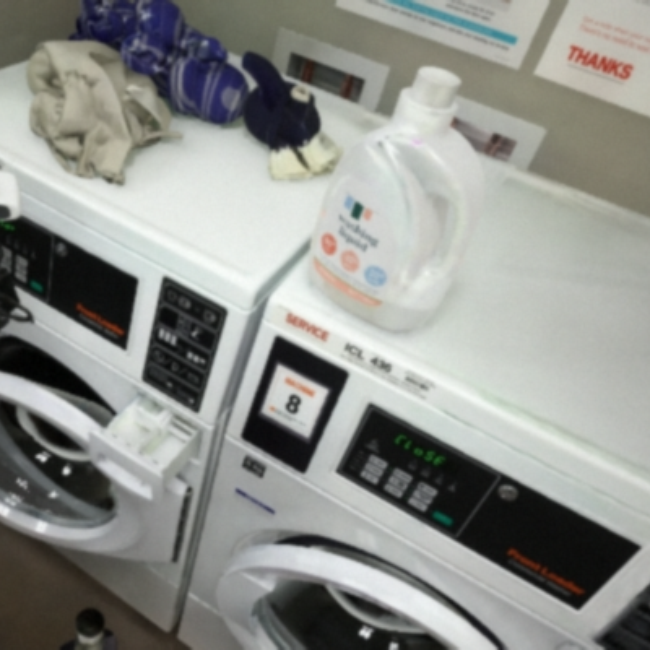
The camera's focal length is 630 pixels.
Question: How wide is the laundry detergent bottle at (431, 169)?
Answer: 181 mm

Question: longest dimension the laundry detergent bottle at (431, 169)
Answer: Around 267 mm, longest side.

Question: What's the camera's distance to the detergent dispenser drawer at (129, 462)?
Answer: Somewhere near 923 mm.

